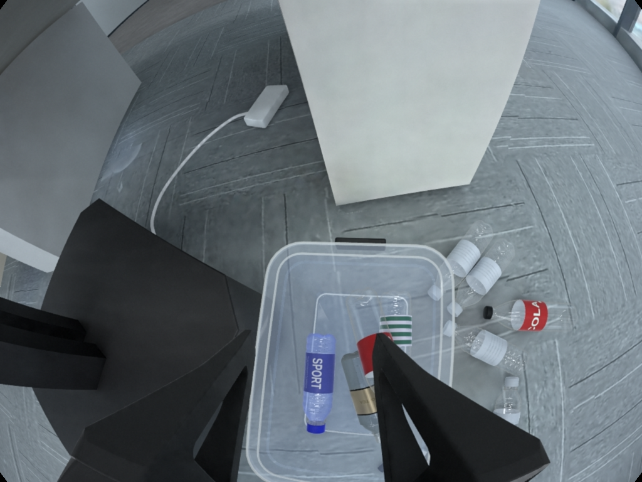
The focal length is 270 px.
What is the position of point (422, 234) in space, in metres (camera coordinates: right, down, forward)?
(0.237, -0.015, 0.608)

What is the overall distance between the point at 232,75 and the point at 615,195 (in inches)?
62.57

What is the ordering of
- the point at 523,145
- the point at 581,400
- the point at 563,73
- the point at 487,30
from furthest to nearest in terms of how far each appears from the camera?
the point at 563,73 → the point at 523,145 → the point at 581,400 → the point at 487,30

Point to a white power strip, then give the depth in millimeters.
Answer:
(267, 105), 819 millimeters

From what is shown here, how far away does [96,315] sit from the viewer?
1.335 feet

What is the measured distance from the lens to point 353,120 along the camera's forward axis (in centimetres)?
39.0

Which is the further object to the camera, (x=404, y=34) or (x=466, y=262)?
(x=466, y=262)

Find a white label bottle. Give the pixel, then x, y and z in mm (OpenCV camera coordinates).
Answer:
(493,350), at (338, 215, 432)

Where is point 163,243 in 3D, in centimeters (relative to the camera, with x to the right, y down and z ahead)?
(-28.2, 0.4, 43.4)

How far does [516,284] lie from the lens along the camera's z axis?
519mm

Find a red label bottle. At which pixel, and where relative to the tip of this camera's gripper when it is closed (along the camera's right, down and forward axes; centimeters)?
(565,319), offset (53.5, 12.8, 30.1)

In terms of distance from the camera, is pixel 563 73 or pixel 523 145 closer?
pixel 523 145

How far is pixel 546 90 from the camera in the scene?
2.361ft

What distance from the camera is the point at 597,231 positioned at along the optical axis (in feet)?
1.652

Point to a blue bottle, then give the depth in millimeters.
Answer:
(318, 387), 468 millimeters

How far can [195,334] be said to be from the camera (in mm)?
361

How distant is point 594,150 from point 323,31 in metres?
1.044

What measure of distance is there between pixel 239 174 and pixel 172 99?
730 millimetres

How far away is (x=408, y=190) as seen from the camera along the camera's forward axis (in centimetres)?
59.8

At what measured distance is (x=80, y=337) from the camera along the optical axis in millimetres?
383

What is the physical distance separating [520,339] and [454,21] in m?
0.619
